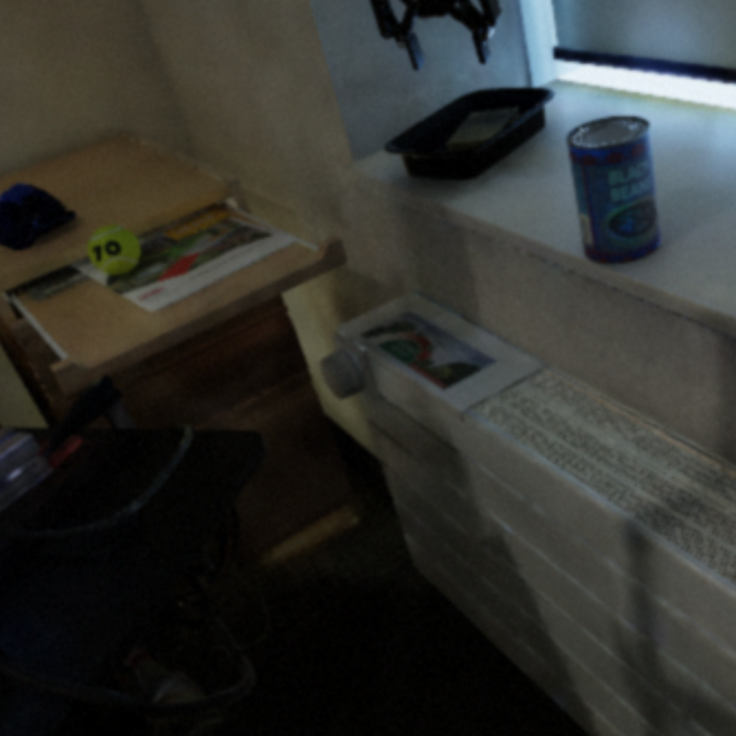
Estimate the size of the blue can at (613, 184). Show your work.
Actual size ≈ 13.4 cm
Edge pixels: (606, 116), (622, 263)
Apparent size = √((622 − 606)² + (263 − 116)²) = 148 px
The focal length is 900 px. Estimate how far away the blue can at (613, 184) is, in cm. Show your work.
Distance from the camera = focal length × actual size ÷ apparent size = 900 × 13.4 ÷ 148 = 81.5 cm
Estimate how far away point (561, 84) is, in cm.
133.4
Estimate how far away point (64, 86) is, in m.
1.689
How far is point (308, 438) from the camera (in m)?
1.631
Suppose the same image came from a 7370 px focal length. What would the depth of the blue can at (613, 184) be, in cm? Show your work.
Distance from the camera = focal length × actual size ÷ apparent size = 7370 × 13.4 ÷ 148 = 667.3 cm
